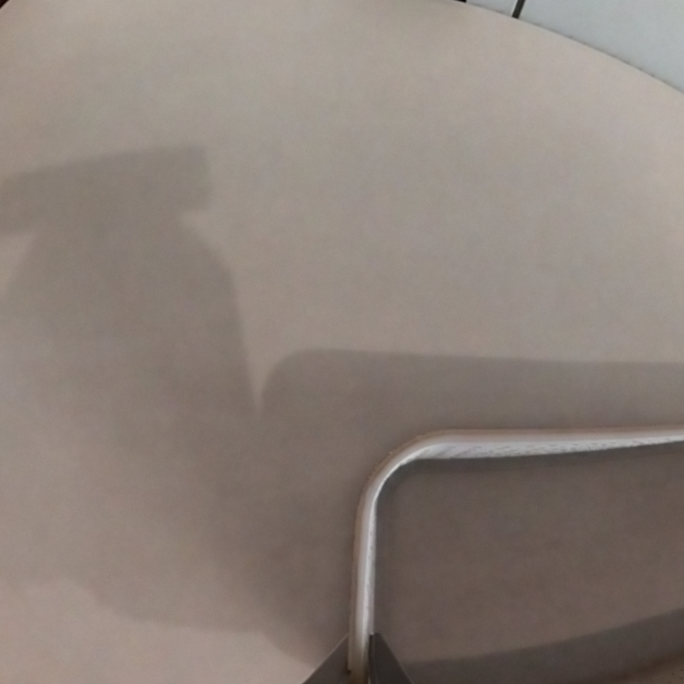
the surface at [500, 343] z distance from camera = 138 mm
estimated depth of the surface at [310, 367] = 136 mm
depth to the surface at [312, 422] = 132 mm
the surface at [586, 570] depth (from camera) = 115 mm
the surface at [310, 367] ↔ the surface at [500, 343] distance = 62 mm
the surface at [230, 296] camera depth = 142 mm
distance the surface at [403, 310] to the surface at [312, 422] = 46 mm
